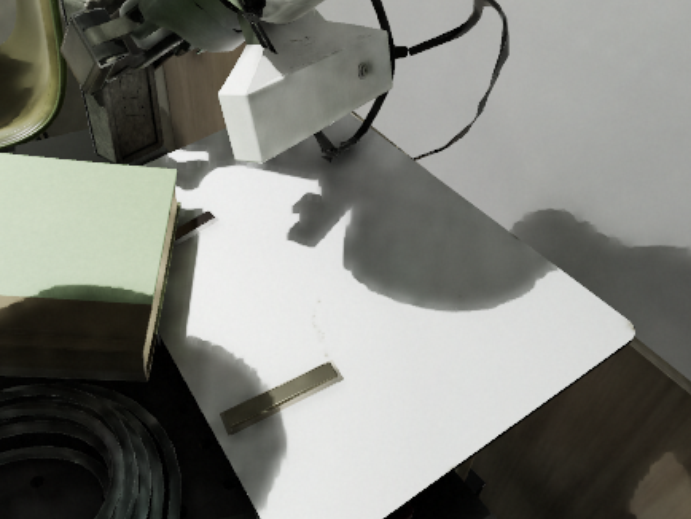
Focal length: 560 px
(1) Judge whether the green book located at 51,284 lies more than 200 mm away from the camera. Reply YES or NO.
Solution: YES
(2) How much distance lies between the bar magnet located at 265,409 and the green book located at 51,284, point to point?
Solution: 125 mm
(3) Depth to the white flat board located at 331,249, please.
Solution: 337 mm
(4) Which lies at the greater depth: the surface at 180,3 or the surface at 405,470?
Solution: The surface at 180,3
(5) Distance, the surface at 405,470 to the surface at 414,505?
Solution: 46 mm
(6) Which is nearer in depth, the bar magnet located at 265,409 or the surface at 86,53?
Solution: The bar magnet located at 265,409
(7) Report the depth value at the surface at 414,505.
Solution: 278 mm
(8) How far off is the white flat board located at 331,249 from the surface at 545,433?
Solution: 419 mm
